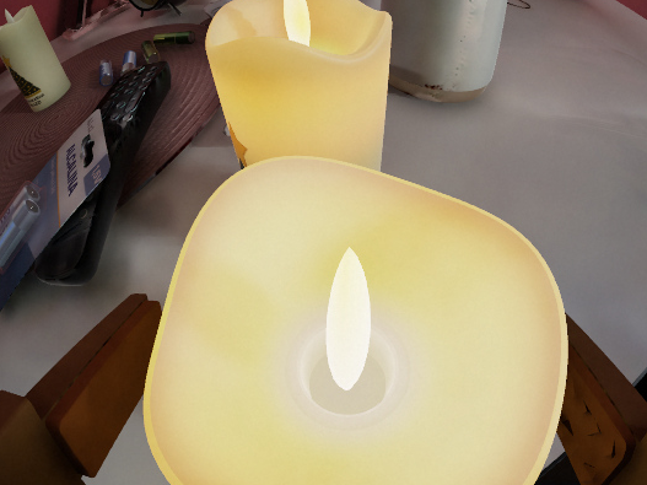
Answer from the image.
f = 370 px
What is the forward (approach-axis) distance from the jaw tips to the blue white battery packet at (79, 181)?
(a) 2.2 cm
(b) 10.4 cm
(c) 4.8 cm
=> b
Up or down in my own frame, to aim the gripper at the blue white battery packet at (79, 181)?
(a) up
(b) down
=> a
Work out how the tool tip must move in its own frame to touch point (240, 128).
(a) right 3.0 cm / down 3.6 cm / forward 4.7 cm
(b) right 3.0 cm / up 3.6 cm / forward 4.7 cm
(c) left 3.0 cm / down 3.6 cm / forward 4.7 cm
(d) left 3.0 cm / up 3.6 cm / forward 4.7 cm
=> d
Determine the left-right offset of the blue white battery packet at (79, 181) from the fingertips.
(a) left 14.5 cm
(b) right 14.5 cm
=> a
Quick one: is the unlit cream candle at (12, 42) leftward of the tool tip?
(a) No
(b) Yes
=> b
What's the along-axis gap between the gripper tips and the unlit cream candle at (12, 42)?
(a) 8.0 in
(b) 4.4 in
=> a
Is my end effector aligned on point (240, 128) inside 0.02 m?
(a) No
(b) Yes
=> a
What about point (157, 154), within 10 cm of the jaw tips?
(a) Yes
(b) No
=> b
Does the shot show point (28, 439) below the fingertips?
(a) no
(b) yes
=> b
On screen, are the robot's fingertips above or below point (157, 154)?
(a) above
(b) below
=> b
